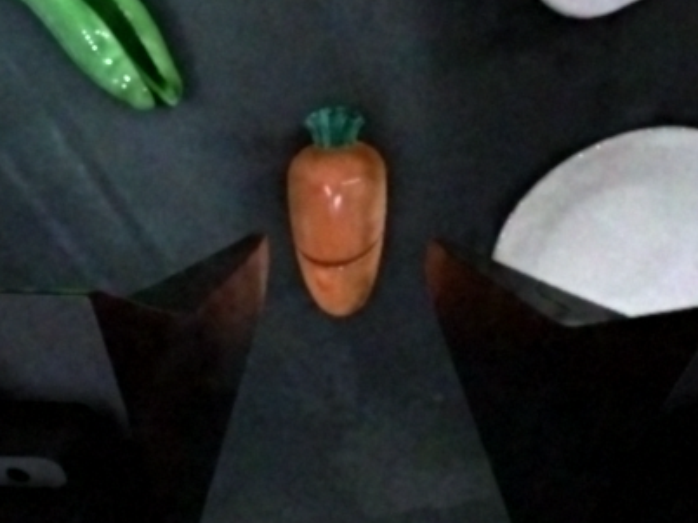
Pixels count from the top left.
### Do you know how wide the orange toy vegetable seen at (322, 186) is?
Approx. 32 mm

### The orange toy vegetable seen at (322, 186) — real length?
Approx. 51 mm

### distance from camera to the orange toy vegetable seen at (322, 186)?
Approx. 123 mm

